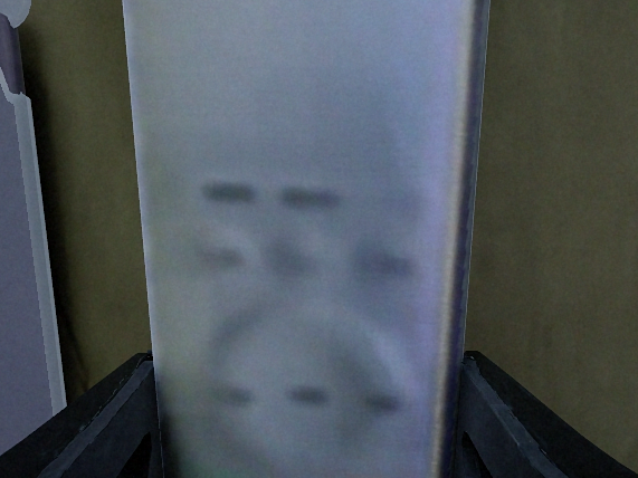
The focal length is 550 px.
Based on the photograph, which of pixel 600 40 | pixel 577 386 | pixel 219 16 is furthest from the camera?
pixel 577 386

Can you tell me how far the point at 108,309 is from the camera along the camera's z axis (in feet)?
0.566

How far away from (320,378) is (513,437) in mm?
33

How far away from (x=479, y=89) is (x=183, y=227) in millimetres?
48

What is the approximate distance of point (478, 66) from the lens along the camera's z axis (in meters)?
0.078

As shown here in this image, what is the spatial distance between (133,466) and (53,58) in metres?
0.117

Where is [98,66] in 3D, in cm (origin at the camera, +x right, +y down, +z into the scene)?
(-6.2, -4.8, 15.4)

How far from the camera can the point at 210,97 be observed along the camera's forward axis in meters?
0.079

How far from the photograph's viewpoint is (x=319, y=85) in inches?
3.10

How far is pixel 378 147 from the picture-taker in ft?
0.265

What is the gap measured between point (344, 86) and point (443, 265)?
31 millimetres

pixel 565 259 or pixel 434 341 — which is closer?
pixel 434 341

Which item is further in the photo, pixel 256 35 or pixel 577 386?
pixel 577 386

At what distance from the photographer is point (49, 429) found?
0.070 meters

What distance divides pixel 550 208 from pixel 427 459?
0.320 ft

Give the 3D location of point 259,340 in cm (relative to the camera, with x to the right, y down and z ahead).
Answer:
(-1.0, 1.6, 8.9)

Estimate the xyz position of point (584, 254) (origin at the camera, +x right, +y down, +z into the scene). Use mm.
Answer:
(80, 5, 168)

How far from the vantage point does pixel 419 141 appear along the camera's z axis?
0.081 meters

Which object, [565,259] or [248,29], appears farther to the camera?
[565,259]

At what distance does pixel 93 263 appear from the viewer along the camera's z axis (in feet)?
0.553

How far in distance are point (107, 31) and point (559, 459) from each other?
0.485 ft

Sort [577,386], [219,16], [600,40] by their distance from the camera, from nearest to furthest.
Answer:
[219,16], [600,40], [577,386]

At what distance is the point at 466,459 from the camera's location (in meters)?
0.090
